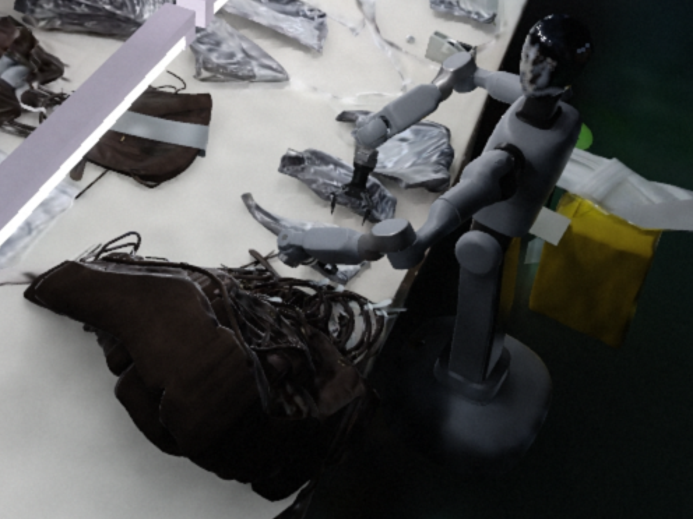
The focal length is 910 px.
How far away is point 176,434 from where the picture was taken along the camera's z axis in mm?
1966

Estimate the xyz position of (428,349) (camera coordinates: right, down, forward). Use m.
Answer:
(0.293, 0.323, 3.244)

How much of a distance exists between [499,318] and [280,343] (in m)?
0.925

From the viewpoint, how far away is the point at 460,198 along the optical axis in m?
2.265

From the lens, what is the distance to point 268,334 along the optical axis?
7.262ft

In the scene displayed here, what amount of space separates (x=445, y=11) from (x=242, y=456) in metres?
2.496

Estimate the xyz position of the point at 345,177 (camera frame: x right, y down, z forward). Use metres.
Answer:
(-0.002, -0.270, 2.996)

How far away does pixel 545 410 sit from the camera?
3.169 m

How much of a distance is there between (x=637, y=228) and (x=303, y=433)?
6.110ft

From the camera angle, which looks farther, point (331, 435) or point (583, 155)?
point (583, 155)

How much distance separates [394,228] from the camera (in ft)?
7.158

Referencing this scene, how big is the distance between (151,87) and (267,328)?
142.2 cm

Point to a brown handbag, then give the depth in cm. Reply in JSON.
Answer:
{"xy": [165, 130], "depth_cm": 310.0}

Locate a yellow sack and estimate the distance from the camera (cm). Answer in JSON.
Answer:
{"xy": [612, 262], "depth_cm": 345.9}

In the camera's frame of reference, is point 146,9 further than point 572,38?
Yes

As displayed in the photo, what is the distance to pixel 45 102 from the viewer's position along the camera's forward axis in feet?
10.222

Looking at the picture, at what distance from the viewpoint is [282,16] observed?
12.049 feet

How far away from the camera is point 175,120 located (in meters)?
3.151

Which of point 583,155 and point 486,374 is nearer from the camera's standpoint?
point 486,374
